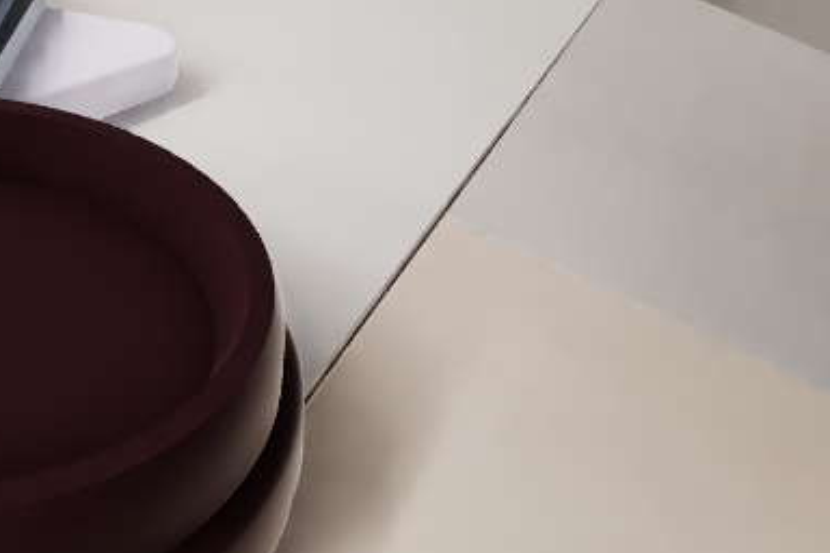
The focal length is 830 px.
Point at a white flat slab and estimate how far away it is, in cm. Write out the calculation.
Position in the image: (61, 57)
Edges: (19, 49), (174, 83)
Apparent size = sqrt((174 - 19)**2 + (83 - 49)**2) = 159 px
Real size ~ 3.2 cm
Distance = focal length * real size / apparent size = 830 * 3.2 / 159 = 16.7 cm
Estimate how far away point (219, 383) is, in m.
0.090
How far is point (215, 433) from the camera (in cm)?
8.7
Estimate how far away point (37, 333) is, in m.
0.102
